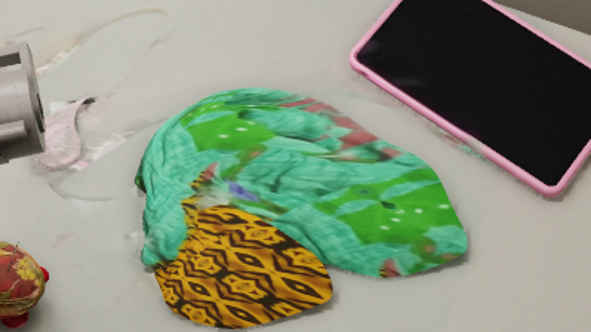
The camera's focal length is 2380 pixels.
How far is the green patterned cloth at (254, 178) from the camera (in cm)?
224.1
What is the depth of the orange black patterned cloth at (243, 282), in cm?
229.9
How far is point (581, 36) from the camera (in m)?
2.416
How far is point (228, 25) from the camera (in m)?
2.393
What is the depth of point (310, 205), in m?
2.213
